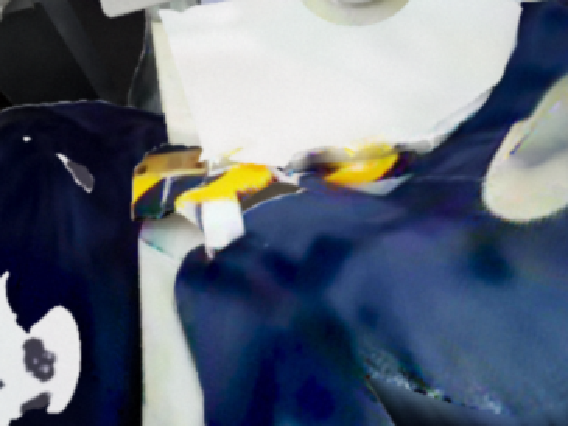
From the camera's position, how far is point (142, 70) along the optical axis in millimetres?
1399

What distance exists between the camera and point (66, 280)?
1100mm

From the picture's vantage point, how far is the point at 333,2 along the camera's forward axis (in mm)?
871

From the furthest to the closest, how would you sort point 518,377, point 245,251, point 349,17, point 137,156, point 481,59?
point 137,156
point 481,59
point 245,251
point 349,17
point 518,377

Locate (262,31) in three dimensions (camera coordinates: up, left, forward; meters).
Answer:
(0.238, 0.029, 1.086)

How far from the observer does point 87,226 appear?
1.104 meters

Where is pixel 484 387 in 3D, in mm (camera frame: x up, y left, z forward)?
(-170, -194, 818)

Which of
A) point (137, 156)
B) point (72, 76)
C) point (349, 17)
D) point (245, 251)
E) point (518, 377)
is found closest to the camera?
point (518, 377)

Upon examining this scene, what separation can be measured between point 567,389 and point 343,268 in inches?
10.17

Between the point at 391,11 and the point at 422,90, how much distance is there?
0.666 feet

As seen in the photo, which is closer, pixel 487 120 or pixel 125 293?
pixel 487 120

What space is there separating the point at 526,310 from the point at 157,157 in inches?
19.99

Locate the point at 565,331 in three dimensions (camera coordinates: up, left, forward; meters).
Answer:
(-0.113, -0.267, 0.805)

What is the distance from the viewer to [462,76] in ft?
3.447

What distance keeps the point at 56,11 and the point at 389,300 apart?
761 mm

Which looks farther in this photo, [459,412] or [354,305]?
[354,305]

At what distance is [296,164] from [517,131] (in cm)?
26.5

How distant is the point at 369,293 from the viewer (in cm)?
89.7

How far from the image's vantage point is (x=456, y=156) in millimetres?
1004

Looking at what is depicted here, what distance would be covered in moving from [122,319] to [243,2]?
0.450 metres

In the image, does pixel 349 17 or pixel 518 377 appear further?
pixel 349 17

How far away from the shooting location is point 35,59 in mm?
1337

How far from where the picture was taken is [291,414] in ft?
2.931
